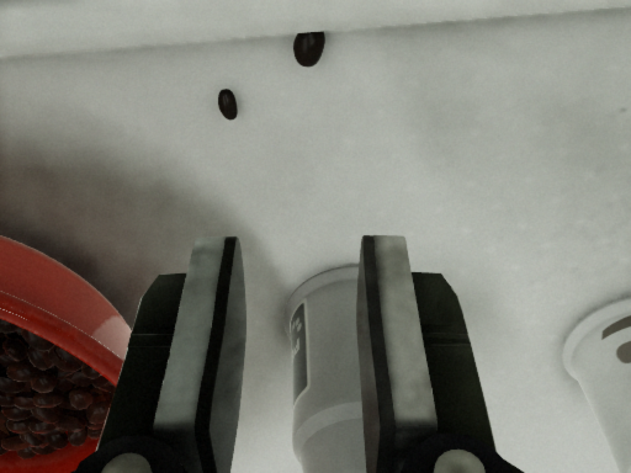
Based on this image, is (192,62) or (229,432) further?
(192,62)

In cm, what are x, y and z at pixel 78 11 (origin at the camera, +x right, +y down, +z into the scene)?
(-4.7, -4.5, 13.4)

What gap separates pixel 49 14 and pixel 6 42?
12 mm

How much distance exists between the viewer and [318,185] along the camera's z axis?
19.0 centimetres

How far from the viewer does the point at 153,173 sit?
0.612ft

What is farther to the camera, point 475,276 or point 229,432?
point 475,276

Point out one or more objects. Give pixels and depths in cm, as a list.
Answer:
- small dark oval bean (229, 112): 17.2 cm

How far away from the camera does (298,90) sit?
17.1cm

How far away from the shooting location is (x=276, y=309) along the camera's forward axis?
8.66 inches

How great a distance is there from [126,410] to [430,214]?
0.13 metres

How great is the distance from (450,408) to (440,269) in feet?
0.43

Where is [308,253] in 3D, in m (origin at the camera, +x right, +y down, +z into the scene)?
(-0.002, 0.005, 0.205)

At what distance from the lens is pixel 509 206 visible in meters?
0.20

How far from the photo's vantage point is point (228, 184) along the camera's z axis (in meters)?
0.19

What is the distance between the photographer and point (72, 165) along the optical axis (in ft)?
0.61

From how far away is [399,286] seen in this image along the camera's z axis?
94mm

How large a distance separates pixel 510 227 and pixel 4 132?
0.14 m

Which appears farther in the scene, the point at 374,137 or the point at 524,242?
the point at 524,242
